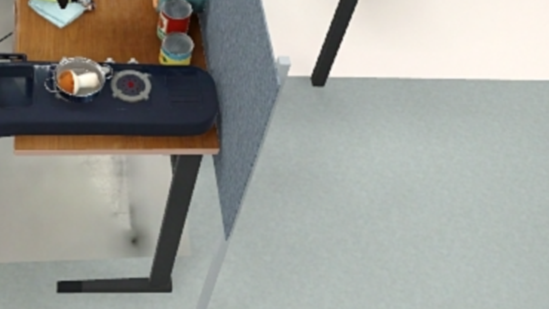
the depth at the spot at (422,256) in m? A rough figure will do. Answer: 2.7 m
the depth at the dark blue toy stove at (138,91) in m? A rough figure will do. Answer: 1.8 m
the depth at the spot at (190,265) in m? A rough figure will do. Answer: 2.5 m
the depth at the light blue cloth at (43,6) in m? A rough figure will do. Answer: 2.0 m
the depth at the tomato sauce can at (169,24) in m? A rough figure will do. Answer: 2.0 m
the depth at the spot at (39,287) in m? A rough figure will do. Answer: 2.3 m
